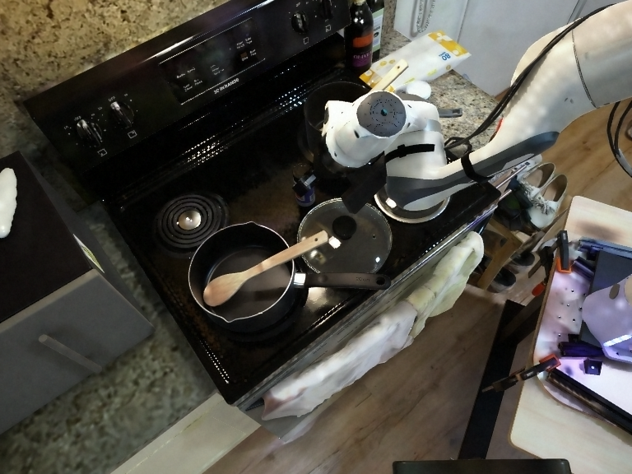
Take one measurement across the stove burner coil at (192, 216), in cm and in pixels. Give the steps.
Actual span ≈ 14.8 cm
Edge pixels: (165, 241), (212, 199)
Span in pixels = √((212 - 165)² + (241 - 199)²) = 63 px
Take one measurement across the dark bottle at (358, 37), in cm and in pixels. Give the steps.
Actual span ≈ 8.1 cm
Edge pixels: (344, 37), (373, 39)
Span in pixels = √((373 - 344)² + (39 - 37)²) = 29 px
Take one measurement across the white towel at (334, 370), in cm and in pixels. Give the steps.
Actual span ≈ 39.7 cm
Edge pixels: (262, 419), (417, 314)
Span in pixels = √((417 - 262)² + (419 - 314)²) = 187 px
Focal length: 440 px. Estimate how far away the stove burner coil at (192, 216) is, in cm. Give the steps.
Distance from the camera = focal length · actual span / span in pixels = 440 · 14.8 / 63 = 103.4 cm
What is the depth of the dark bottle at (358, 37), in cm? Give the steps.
Distance from the camera = focal length · actual span / span in pixels = 440 · 8.1 / 29 = 122.9 cm
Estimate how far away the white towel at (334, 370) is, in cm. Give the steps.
Distance from the camera = focal length · actual span / span in pixels = 440 · 39.7 / 187 = 93.4 cm
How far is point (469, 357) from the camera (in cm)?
173.1
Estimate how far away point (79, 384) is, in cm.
91.5
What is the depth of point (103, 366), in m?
0.931
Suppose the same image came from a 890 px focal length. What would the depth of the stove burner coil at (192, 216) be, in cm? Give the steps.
Distance from the camera = focal length · actual span / span in pixels = 890 · 14.8 / 63 = 209.1 cm
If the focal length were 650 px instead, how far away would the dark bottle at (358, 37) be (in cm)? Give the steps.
Distance from the camera = focal length · actual span / span in pixels = 650 · 8.1 / 29 = 181.6 cm
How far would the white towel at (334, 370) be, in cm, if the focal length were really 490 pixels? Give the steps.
Distance from the camera = focal length · actual span / span in pixels = 490 · 39.7 / 187 = 104.0 cm
